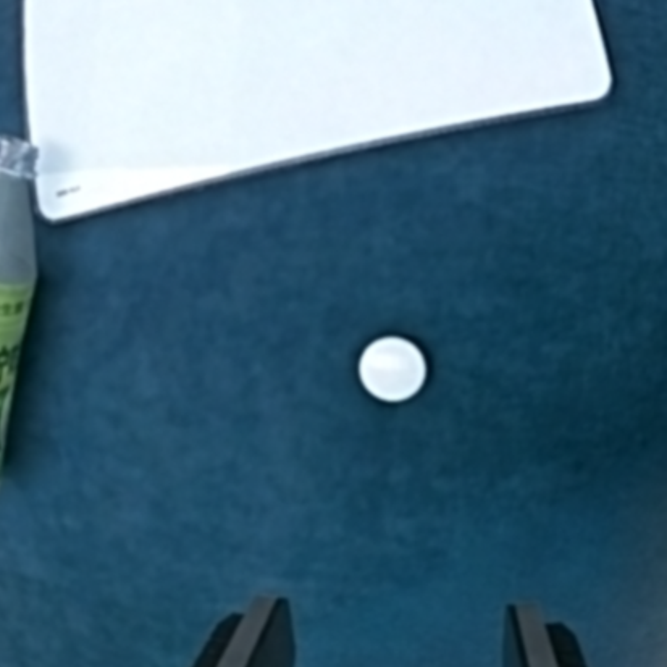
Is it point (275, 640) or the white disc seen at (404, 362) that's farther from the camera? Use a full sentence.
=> Looking at point (275, 640) and the white disc seen at (404, 362), the one further back is the white disc seen at (404, 362).
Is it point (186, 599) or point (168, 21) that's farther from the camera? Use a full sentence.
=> Looking at point (186, 599) and point (168, 21), the one further back is point (186, 599).
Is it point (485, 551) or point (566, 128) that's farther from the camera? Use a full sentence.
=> Looking at point (485, 551) and point (566, 128), the one further back is point (485, 551).
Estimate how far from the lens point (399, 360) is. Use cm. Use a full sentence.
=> The estimated depth of point (399, 360) from the camera is 25 centimeters.
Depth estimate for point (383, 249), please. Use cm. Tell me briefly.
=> The camera sees point (383, 249) at a depth of 25 centimeters.
